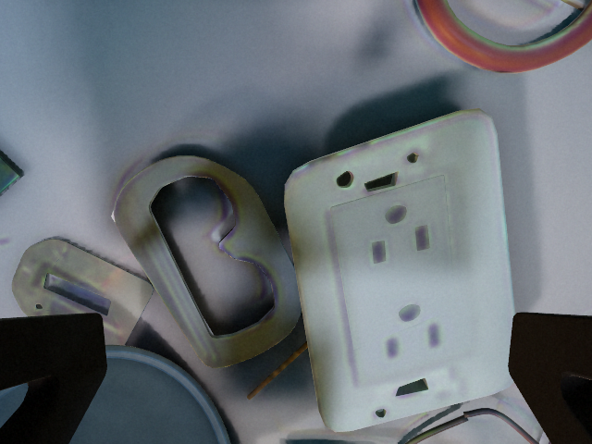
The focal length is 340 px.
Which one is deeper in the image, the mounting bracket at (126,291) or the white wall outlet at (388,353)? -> The mounting bracket
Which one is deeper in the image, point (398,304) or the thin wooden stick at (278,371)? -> The thin wooden stick at (278,371)
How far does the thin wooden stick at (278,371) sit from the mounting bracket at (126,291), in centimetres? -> 7.8 cm
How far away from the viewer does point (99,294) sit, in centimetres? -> 15.4 cm
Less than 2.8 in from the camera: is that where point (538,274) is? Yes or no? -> No
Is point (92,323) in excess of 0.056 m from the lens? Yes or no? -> Yes
